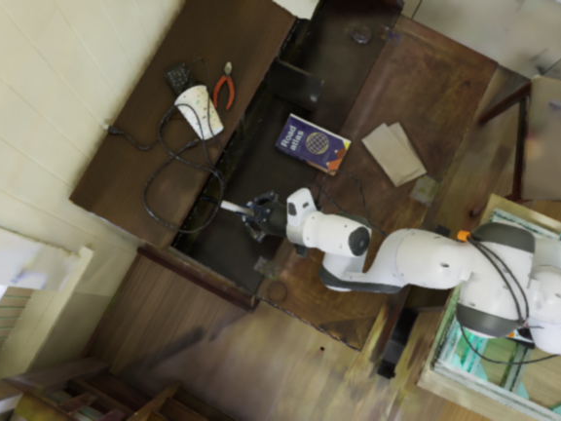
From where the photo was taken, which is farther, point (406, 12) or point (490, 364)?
point (406, 12)

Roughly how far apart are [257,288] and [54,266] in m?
0.556

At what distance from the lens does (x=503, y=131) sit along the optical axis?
8.580 ft

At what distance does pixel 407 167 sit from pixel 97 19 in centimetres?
95.8

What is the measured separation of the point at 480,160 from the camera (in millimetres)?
2588

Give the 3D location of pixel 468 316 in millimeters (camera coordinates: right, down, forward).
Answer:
(341, 191, 1085)

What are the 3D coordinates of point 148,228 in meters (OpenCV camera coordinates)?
(-0.318, 0.043, 1.412)

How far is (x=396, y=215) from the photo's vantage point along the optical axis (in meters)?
1.715

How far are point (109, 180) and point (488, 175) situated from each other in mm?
1744

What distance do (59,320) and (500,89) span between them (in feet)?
6.725

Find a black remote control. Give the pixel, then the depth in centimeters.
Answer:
[176, 84], 145.2 centimeters

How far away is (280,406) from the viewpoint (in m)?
2.379

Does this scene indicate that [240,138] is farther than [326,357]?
No

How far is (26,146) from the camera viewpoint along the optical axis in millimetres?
1160

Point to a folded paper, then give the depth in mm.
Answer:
(389, 150), 1741 mm

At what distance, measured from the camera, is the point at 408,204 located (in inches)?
67.85

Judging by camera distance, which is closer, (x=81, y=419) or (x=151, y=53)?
(x=151, y=53)

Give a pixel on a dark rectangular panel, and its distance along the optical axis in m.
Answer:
[295,90], 1.651 m

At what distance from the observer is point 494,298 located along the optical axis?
1066mm

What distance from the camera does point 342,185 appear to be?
1.718 metres

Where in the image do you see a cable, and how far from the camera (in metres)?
(191, 143), 1.437 metres
